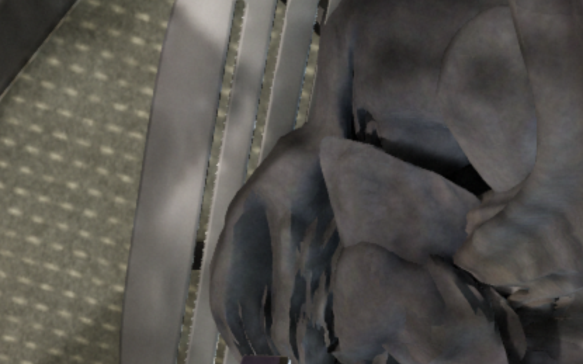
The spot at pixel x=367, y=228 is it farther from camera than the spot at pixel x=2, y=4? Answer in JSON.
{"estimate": false}
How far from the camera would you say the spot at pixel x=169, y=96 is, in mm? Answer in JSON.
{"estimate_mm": 675}
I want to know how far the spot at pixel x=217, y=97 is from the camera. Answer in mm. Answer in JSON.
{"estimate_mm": 669}
